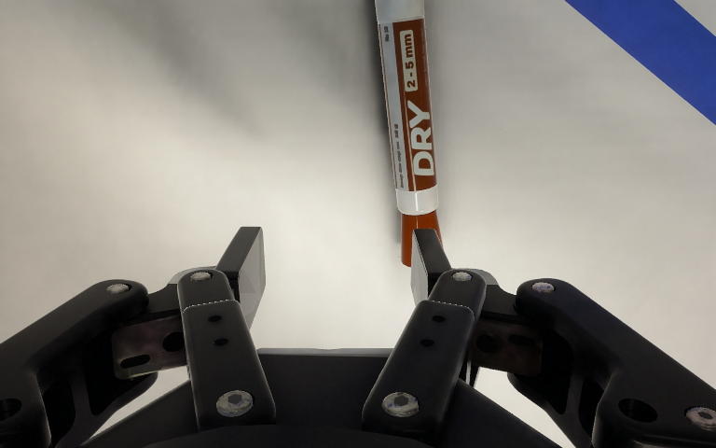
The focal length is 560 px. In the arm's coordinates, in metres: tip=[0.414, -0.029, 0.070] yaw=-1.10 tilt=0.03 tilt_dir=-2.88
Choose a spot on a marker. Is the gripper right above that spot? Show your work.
Marker: at (409, 77)
Where the gripper would land: (344, 194)
Gap right in the image ~ 0.025 m
Gap up in the image ~ 0.053 m
Image right, in the arm's axes = (cos(yaw), sin(yaw)) = (cos(-1.10), sin(-1.10)) = (0.454, -0.891)
Image up, in the arm's axes = (-sin(yaw), cos(yaw)) = (0.891, 0.454)
Move = gap right * image right + gap up * image up = 0.025 * (0.454, -0.891) + 0.053 * (0.891, 0.454) = (0.059, 0.002) m
Goal = tip + move = (0.414, -0.029) + (0.059, 0.002) = (0.473, -0.027) m
Distance to move = sqrt(0.059**2 + 0.002**2) = 0.059 m
Lined up (within 0.02 m)? 0.059 >= 0.02, so no
